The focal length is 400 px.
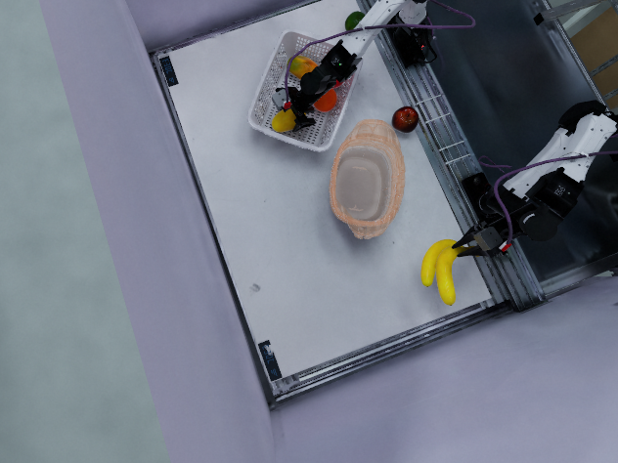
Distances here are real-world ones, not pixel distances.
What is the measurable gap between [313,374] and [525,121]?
104.4cm

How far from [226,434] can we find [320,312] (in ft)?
2.663

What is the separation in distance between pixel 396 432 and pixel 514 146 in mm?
979

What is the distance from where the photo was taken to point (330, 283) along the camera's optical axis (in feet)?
4.077

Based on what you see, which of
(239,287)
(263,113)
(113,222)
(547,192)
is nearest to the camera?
(113,222)

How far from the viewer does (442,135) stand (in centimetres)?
135.6

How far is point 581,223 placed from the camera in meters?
1.372

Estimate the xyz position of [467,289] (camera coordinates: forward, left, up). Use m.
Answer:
(1.296, -0.458, -0.172)

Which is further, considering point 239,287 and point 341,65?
point 239,287

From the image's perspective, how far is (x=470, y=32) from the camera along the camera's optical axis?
141.5 cm

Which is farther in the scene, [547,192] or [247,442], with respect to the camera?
[547,192]

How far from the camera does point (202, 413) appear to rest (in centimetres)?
34.7

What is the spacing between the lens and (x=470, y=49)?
4.616ft

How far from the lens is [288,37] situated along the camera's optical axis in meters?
1.238

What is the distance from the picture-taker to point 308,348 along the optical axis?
1209 millimetres

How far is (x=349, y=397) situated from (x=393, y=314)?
279 mm

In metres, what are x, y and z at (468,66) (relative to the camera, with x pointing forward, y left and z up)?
(1.397, -0.511, 0.544)
